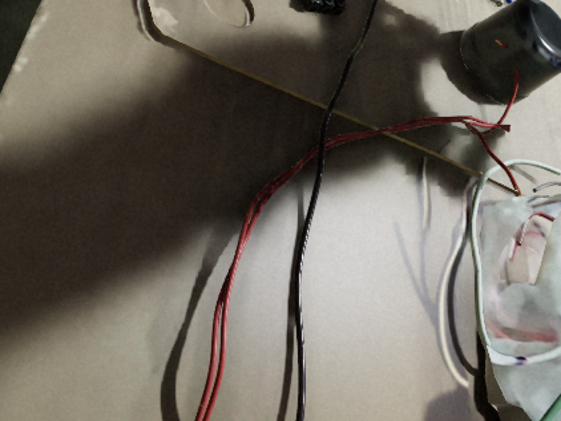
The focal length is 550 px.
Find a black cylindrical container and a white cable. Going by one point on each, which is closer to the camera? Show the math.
Black cylindrical container: at (544, 41), depth ≈ 40.3 cm
White cable: at (472, 229), depth ≈ 35.7 cm
Compare the depths: 35.7 < 40.3
Closer: white cable
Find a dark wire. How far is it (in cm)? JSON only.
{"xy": [302, 371], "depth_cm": 25.4}
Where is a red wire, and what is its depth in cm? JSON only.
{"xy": [218, 306], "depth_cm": 24.0}
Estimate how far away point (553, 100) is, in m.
0.490
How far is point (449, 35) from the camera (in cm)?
44.7
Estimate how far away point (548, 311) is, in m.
0.326
